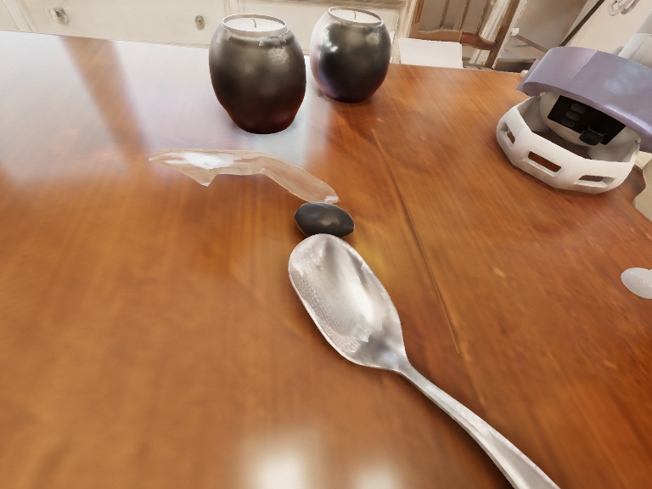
From where the picture was taken, the chair at pixel (476, 42) is about 128.0 cm away.
Looking at the metal spoon at pixel (358, 308) and the black candle holder at pixel (272, 90), the one further back is the black candle holder.
Pixel (558, 401) appears at a camera distance of 12.3 cm.
Given pixel (527, 383) and pixel (501, 92), the farther one from the lens is pixel (501, 92).
For pixel (619, 149) versus pixel (196, 42), the deeper object is pixel (196, 42).
The segment joining the black candle holder at pixel (272, 90) and the chair at pixel (476, 42) has a length of 150.1 cm.
Looking through the camera, pixel (419, 378) is about 11.6 cm away.
